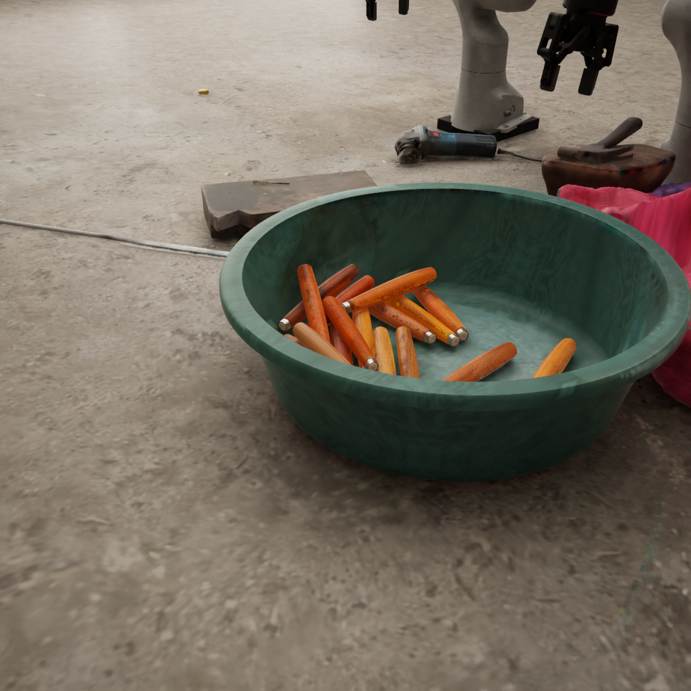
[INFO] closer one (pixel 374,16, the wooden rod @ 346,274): The wooden rod @ 346,274.
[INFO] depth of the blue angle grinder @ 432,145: 1.92 m.
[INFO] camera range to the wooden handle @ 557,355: 1.16 m.
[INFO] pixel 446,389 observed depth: 0.85 m.
